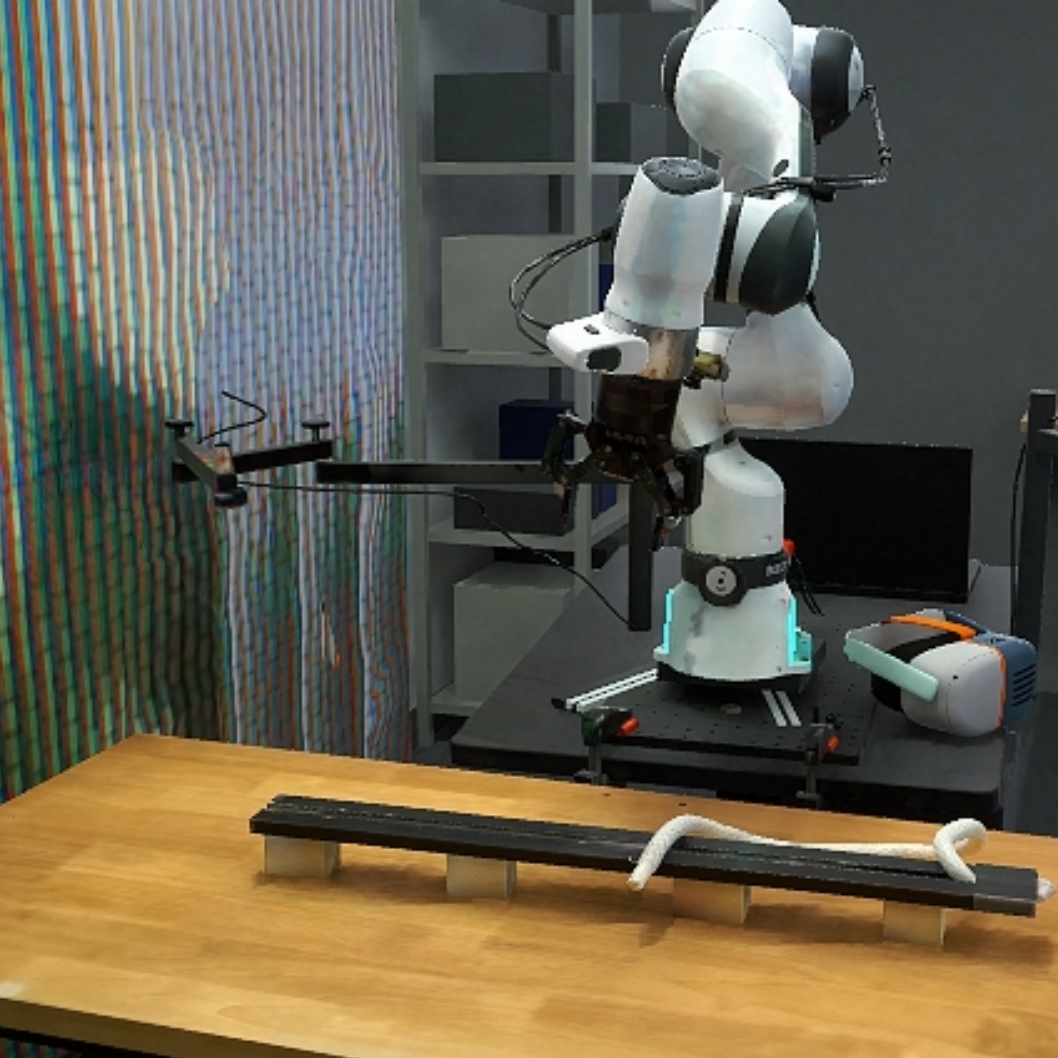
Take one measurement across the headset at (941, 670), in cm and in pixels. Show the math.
Actual size ≈ 22.1 cm
Edge pixels: (848, 633), (1030, 705)
Size in pixels = √((1030 - 848)² + (705 - 633)²) = 196 px
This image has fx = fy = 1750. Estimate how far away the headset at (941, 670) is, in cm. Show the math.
Depth = focal length · actual size / size in pixels = 1750 · 22.1 / 196 = 197.3 cm
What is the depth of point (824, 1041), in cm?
126.3
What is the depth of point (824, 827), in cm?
168.1
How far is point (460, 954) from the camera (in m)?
1.405
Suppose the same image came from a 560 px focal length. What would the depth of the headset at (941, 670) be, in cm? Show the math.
Depth = focal length · actual size / size in pixels = 560 · 22.1 / 196 = 63.1 cm
